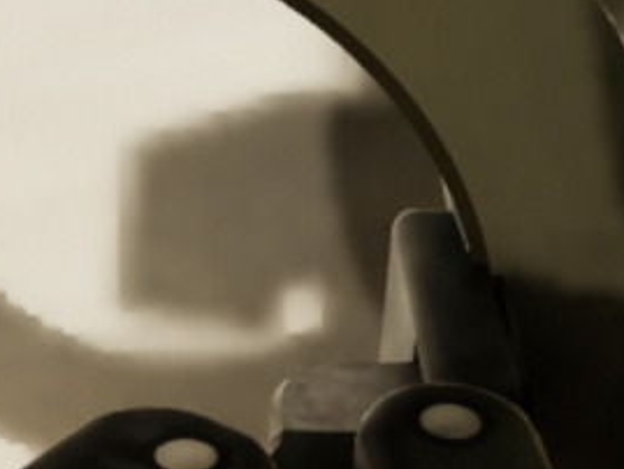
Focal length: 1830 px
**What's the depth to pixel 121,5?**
The distance from the camera to pixel 121,5 is 26.3 cm.

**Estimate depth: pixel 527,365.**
Pixel 527,365 lies at roughly 16.0 cm from the camera.

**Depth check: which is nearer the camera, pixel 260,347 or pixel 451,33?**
Of pixel 260,347 and pixel 451,33, the lower depth value goes to pixel 451,33.

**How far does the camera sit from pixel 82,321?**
Pixel 82,321 sits 28.3 cm from the camera.

